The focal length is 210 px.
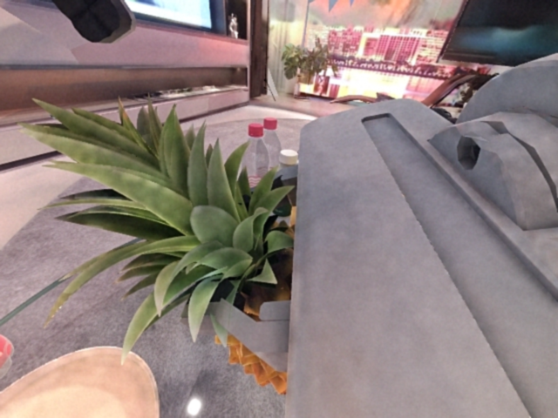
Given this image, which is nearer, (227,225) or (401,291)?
(401,291)

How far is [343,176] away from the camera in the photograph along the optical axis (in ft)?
0.294

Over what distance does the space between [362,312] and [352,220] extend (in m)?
0.030

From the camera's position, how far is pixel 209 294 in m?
0.071

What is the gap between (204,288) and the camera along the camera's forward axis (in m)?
0.076

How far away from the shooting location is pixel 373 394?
0.123ft

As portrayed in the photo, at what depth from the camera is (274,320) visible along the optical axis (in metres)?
0.062

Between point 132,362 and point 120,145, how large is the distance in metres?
0.320

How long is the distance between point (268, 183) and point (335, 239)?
54mm

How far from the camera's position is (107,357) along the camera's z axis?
26.5cm

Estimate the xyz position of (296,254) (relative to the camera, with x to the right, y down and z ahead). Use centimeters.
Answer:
(0.6, 1.5, 6.8)

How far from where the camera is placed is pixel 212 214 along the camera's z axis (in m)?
0.066

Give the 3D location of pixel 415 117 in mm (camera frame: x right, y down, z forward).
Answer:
(69, -46, 106)

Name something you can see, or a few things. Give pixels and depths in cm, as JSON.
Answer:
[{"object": "pineapple", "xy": [187, 247], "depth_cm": 8.3}]

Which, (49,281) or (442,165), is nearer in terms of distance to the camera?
(442,165)

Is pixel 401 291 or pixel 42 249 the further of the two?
pixel 42 249

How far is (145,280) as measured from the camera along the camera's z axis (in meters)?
0.088

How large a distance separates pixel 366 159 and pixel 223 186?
0.063m
